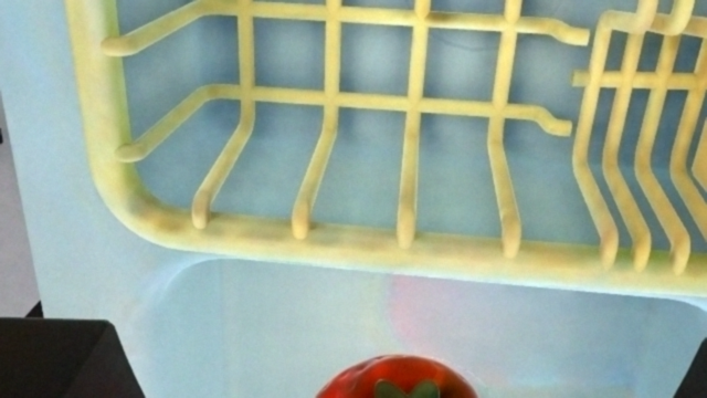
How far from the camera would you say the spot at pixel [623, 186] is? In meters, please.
Roughly 0.171m from the viewpoint.
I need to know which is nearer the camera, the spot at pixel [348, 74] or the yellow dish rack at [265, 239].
The yellow dish rack at [265, 239] is closest.
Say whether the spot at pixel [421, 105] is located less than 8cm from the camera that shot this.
No
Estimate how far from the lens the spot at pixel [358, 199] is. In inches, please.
Around 7.1in.
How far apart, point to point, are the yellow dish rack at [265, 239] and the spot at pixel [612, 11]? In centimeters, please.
Close to 9.9cm.
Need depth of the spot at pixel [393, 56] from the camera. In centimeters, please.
The spot at pixel [393, 56] sits about 19.9cm away.
